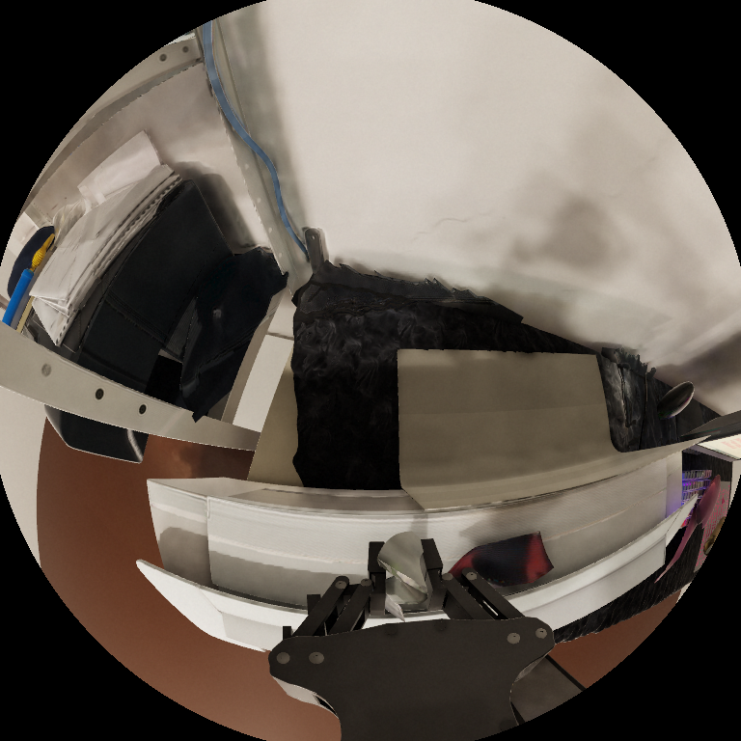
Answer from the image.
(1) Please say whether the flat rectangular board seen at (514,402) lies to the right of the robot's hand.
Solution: Yes
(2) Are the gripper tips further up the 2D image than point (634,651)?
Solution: Yes
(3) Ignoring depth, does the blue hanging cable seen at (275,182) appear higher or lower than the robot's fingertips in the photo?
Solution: Higher
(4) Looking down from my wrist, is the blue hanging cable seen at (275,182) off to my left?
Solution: Yes
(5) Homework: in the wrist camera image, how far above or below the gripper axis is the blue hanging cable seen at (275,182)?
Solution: Up 29.3 centimetres
